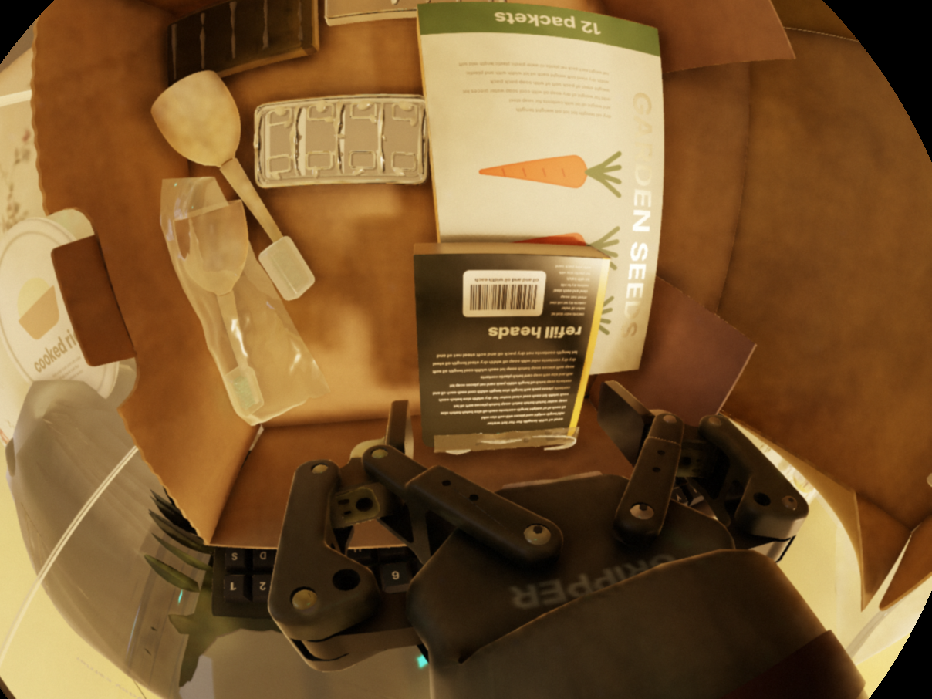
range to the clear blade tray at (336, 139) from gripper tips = 0.14 m
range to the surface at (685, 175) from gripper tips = 0.17 m
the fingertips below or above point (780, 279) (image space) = below
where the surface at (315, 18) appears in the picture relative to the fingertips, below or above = above
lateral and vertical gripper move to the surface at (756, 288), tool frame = 0.17 m to the right, then 0.06 m up
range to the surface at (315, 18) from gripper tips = 0.20 m
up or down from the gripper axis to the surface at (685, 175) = up
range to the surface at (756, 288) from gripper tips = 0.19 m
